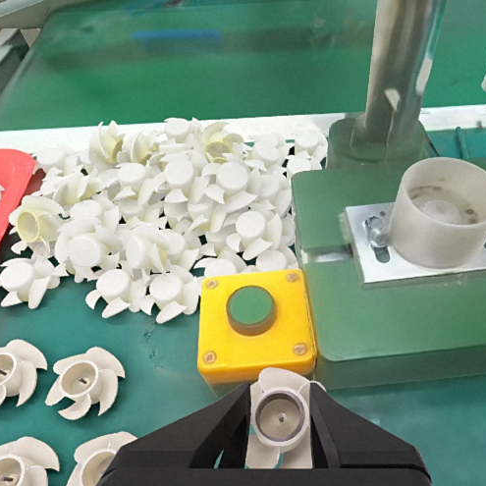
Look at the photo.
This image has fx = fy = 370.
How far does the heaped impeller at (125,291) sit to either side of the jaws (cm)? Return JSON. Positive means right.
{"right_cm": -12.1}
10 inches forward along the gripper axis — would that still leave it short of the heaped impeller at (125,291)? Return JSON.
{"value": false}
